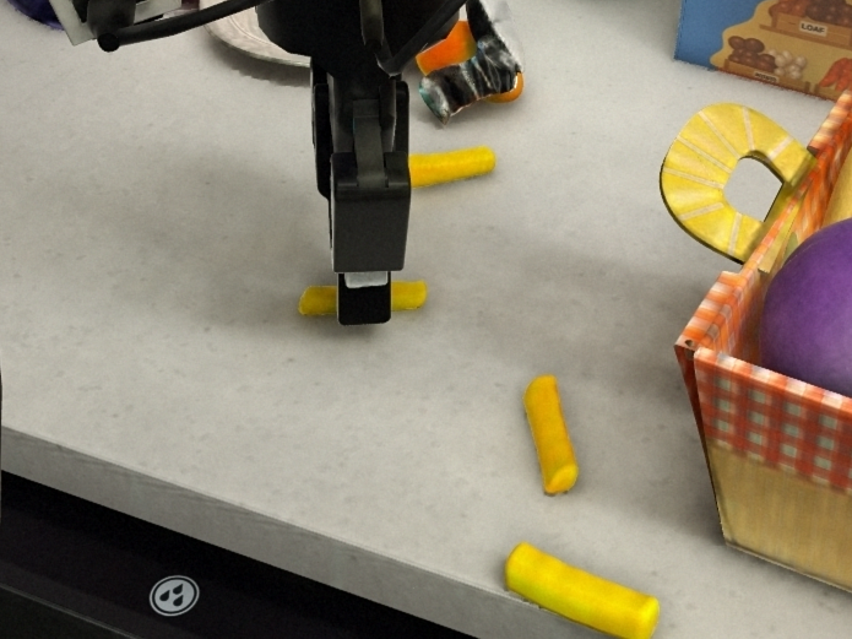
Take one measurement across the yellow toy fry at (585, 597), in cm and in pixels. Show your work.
Physical size ≈ 5.3 cm
Edges: (506, 564), (655, 627)
Size in the image = √((655 − 506)² + (627 − 564)²) = 162 px
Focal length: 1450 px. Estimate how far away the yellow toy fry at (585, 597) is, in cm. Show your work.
Distance from the camera = focal length × physical size ÷ size in the image = 1450 × 5.3 ÷ 162 = 47.4 cm
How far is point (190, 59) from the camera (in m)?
0.793
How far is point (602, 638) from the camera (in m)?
0.489
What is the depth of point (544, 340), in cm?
60.3
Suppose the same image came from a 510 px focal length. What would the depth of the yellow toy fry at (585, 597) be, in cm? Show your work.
Distance from the camera = focal length × physical size ÷ size in the image = 510 × 5.3 ÷ 162 = 16.7 cm
